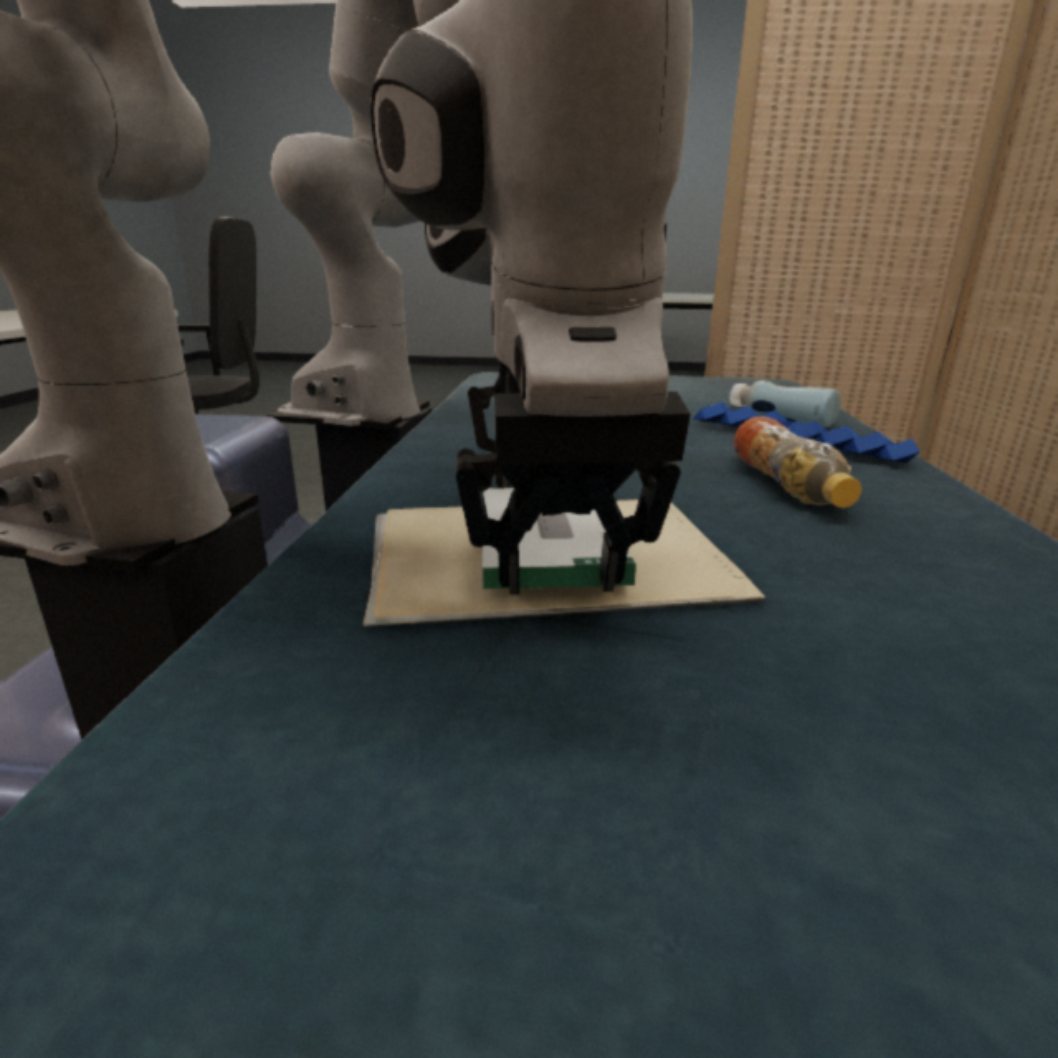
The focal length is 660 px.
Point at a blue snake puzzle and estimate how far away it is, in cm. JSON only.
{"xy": [903, 452], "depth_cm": 81.1}
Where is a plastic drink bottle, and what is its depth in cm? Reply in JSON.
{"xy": [797, 463], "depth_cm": 67.2}
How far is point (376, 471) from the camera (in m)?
0.78
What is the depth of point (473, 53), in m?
0.29
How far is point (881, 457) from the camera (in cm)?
82.8
